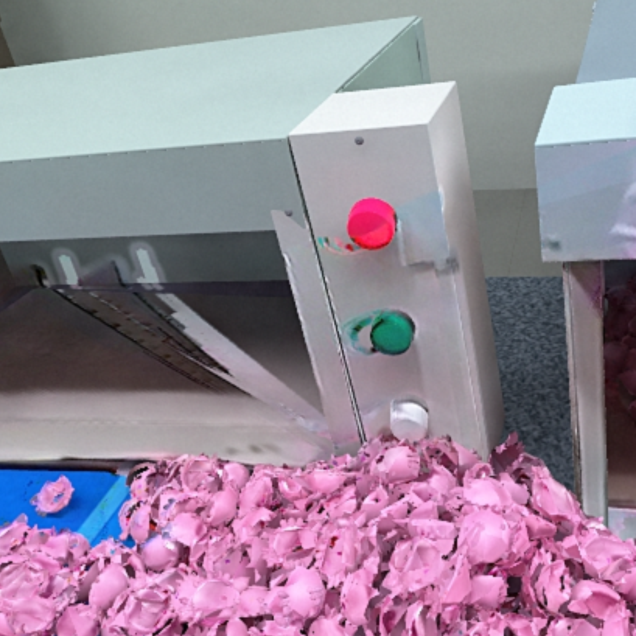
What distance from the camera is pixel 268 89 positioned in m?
0.541

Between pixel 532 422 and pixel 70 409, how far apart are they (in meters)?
0.414

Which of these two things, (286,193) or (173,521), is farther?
(173,521)

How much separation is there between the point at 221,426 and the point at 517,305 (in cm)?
30.8

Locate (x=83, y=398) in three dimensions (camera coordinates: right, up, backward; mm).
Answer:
(-219, -73, -723)

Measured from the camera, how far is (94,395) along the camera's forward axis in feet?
2.374

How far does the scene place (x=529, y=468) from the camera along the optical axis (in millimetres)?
507

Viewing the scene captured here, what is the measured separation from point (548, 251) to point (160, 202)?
0.836 ft

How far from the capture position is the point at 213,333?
782 mm

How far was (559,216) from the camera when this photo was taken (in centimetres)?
34.7

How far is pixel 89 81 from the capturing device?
2.260ft

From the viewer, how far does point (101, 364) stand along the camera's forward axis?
772mm

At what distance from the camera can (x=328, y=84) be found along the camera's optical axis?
0.520 m

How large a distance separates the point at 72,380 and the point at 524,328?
0.442 metres

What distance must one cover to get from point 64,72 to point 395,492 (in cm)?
54.5

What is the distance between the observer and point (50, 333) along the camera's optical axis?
855 mm

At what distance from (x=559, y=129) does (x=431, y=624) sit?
0.841ft

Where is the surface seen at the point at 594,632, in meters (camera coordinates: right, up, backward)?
(0.139, -0.156, -0.385)

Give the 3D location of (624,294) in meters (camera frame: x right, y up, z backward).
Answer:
(0.271, 0.022, -0.646)
